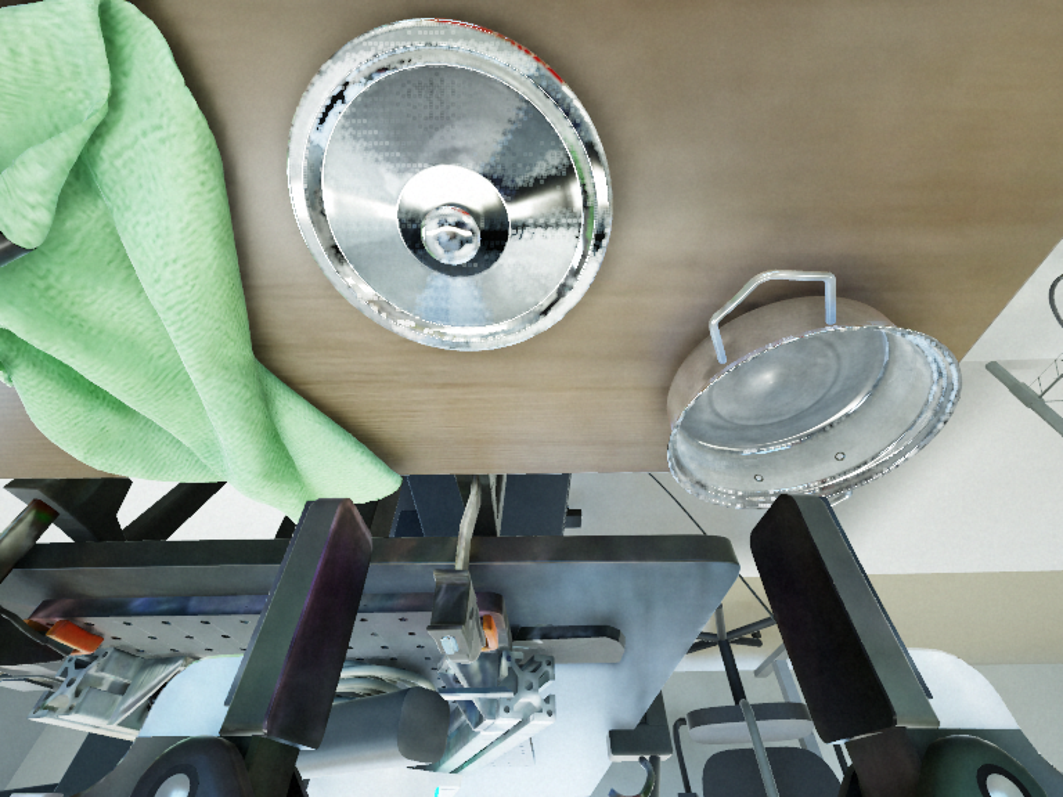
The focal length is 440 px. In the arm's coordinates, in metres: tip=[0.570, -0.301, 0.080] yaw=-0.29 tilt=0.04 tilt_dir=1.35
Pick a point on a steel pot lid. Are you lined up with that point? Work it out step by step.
Steel pot lid: pixel (471, 213)
Spot straight below the gripper: (551, 295)
Gap right in the image ≈ -0.026 m
Gap up in the image ≈ 0.030 m
Image right, in the arm's axes = (cos(yaw), sin(yaw)) = (cos(-0.29), sin(-0.29)) = (0.958, -0.286)
Image up, in the arm's axes = (-sin(yaw), cos(yaw)) = (0.286, 0.958)
Move = gap right × image right + gap up × image up = -0.026 × (0.958, -0.286) + 0.030 × (0.286, 0.958) = (-0.016, 0.036) m
Goal = tip + move = (0.570, -0.301) + (-0.016, 0.036) = (0.554, -0.265) m
Distance to move = √((-0.016)² + 0.036²) = 0.039 m
Lined up (within 0.02 m)? 0.039 ≥ 0.02, so no
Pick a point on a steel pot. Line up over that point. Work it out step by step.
Steel pot: pixel (749, 386)
Spot straight below the gripper: (551, 295)
Gap right in the image ≈ 0.085 m
Gap up in the image ≈ -0.044 m
Image right, in the arm's axes = (cos(yaw), sin(yaw)) = (cos(-0.29), sin(-0.29)) = (0.958, -0.286)
Image up, in the arm's axes = (-sin(yaw), cos(yaw)) = (0.286, 0.958)
Move = gap right × image right + gap up × image up = 0.085 × (0.958, -0.286) + (-0.044) × (0.286, 0.958) = (0.069, -0.066) m
Goal = tip + move = (0.570, -0.301) + (0.069, -0.066) = (0.639, -0.367) m
Distance to move = √(0.069² + (-0.066)²) = 0.095 m
Already lined up (within 0.02 m)? 0.095 ≥ 0.02, so no
